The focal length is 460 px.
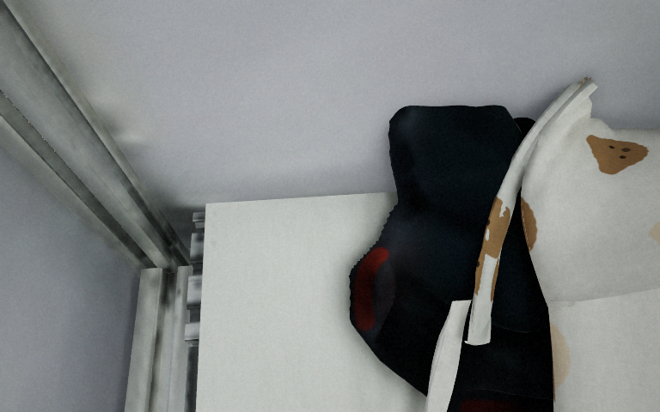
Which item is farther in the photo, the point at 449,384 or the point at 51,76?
the point at 449,384

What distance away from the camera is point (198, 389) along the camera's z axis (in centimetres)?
24.7

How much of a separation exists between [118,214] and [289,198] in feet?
0.341

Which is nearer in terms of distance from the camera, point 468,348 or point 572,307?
point 572,307

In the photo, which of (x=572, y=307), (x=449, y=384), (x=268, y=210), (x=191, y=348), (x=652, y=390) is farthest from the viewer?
(x=268, y=210)

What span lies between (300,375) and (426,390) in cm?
6.8

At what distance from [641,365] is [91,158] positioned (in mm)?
245

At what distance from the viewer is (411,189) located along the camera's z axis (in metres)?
0.250

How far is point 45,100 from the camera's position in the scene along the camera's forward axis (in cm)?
17.3

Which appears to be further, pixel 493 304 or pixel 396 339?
pixel 396 339

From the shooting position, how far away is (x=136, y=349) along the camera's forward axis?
0.949 feet

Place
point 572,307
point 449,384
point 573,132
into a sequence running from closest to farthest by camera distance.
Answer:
point 572,307, point 449,384, point 573,132

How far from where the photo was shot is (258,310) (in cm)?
26.7

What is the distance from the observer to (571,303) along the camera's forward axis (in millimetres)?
192

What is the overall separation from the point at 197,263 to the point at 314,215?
0.273 feet

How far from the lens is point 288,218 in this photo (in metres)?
0.296

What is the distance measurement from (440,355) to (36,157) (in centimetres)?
20.4

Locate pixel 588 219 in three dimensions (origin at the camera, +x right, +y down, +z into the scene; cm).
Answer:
(11.7, 0.6, 20.6)

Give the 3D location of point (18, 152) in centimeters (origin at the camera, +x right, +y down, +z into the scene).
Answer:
(-13.3, -2.3, 19.5)

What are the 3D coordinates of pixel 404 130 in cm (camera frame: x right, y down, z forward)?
(3.8, -3.9, 23.4)

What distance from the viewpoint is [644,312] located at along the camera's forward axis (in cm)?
17.7

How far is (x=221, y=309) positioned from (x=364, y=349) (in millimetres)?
87

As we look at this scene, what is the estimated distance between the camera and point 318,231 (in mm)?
292
